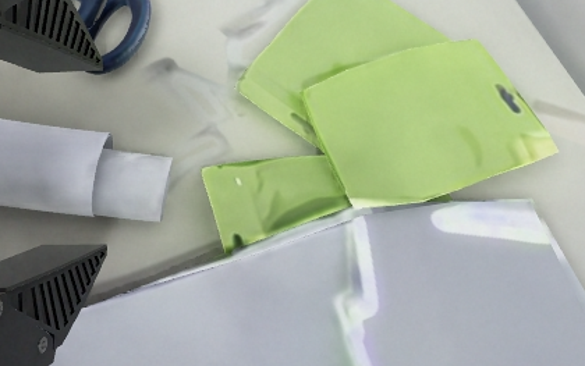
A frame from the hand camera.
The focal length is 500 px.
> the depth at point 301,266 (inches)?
Point 301,266 has a depth from the camera of 11.7 inches.
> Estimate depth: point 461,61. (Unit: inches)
The z-distance from the camera to point 461,61 is 14.9 inches.
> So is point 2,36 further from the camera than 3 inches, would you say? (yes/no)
Yes
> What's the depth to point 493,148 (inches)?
The range from the camera to point 493,148 is 13.9 inches.
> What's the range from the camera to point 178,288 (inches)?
The estimated depth of point 178,288 from the camera is 10.8 inches.
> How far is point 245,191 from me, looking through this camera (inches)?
The camera is separated from point 245,191 by 12.0 inches.
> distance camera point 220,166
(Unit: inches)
From where the picture was taken, point 220,166 is about 11.9 inches away.
